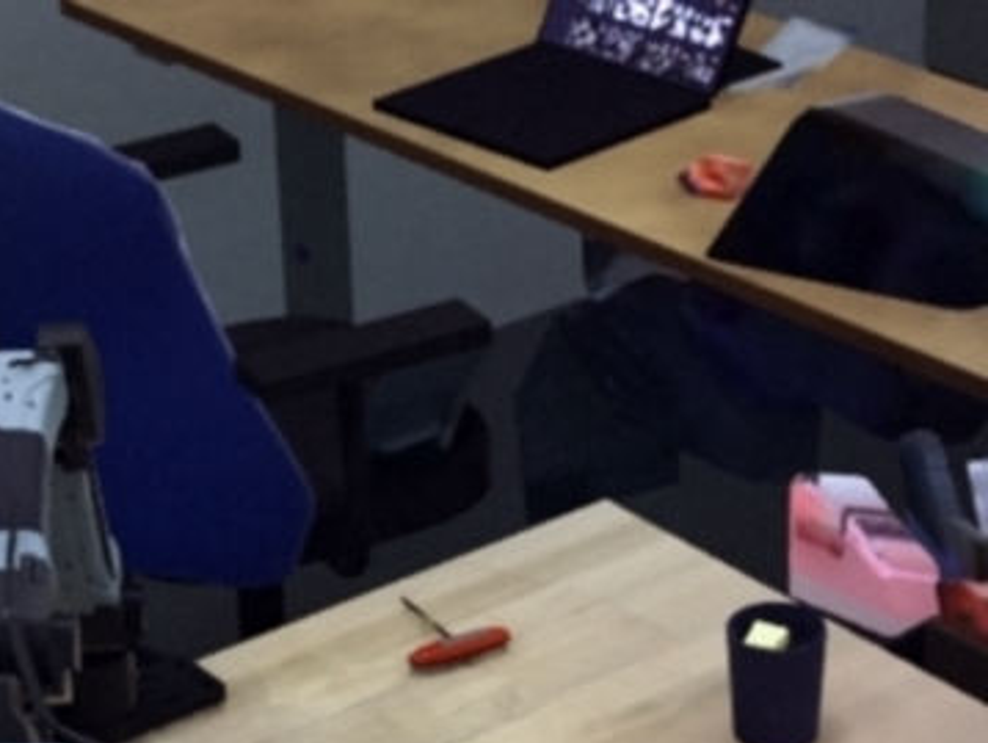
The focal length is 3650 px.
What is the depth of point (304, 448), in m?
3.959
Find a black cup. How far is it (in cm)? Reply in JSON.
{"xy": [771, 689], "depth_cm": 263.7}
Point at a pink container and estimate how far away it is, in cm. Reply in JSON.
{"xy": [856, 559], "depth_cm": 307.8}
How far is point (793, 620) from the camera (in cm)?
268.4
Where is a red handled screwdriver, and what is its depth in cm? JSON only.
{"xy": [462, 644], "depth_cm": 280.3}
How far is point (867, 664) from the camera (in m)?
2.775
